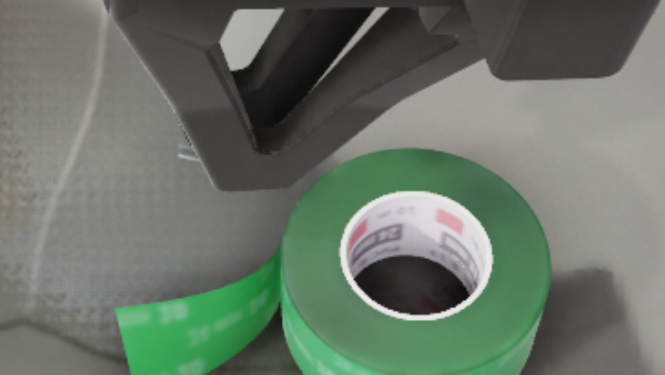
(1) Kindly provide the distance between the green tape roll at (359, 346) and the spot at (605, 261).
Solution: 3in
(2) Kindly provide the distance between the spot at (11, 284) and the spot at (467, 233).
Solution: 4in
(3) Kindly provide the distance between the spot at (529, 53) and the spot at (370, 359).
Solution: 4in
(4) Kindly provide the distance between the spot at (563, 288) and the spot at (234, 88).
Solution: 4in
(5) Next: the green tape roll at (359, 346) or the spot at (529, 53), which is closer to the camera?
Solution: the spot at (529, 53)
(6) How much distance separates the camera from the spot at (11, 284)?
Solution: 11in
(7) The spot at (467, 233) or the spot at (234, 88), which one's closer?
Solution: the spot at (234, 88)
